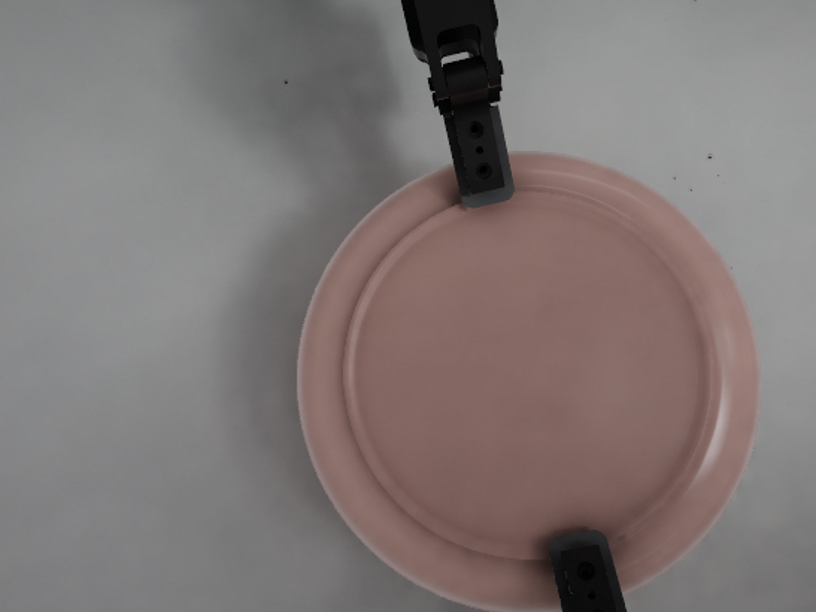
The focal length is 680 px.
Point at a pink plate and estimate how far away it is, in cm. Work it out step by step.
Pixel: (469, 321)
Edge pixels: (306, 441), (751, 322)
Size in pixels = √((751 - 306)² + (441 - 322)²) = 461 px
True size ≈ 18.7 cm
Distance = focal length · true size / size in pixels = 680 · 18.7 / 461 = 27.6 cm
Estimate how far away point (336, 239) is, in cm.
40.0
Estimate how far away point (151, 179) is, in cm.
41.5
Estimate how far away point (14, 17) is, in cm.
43.7
